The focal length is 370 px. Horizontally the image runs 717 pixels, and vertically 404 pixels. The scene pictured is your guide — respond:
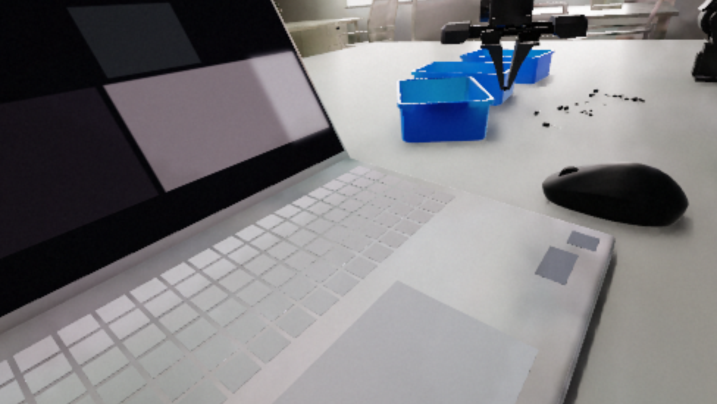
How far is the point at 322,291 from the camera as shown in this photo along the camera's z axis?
22.5 centimetres

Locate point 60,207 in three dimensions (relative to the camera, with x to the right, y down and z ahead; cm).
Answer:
(-18.2, 0.3, 22.4)

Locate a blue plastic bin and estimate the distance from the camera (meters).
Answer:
(444, 119), 0.477 meters

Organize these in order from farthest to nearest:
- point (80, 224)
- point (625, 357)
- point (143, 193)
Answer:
point (143, 193) → point (80, 224) → point (625, 357)

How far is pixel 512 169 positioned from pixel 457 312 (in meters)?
0.246

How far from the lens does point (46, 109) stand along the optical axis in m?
0.223

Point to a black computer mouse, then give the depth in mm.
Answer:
(620, 203), 296 mm

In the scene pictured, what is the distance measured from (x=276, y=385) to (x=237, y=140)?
0.657 feet

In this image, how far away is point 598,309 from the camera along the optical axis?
0.758 ft

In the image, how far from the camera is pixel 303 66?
0.366 metres

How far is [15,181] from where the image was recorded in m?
0.210

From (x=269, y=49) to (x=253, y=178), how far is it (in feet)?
0.421

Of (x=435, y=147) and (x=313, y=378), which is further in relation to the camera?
(x=435, y=147)

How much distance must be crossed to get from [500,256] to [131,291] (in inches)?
9.17

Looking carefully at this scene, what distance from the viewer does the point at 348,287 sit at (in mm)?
228

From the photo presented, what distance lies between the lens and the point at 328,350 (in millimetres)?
191

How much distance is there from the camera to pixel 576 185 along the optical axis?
316mm

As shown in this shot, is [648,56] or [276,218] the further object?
[648,56]

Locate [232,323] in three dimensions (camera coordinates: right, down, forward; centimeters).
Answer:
(-6.9, 6.5, 20.6)
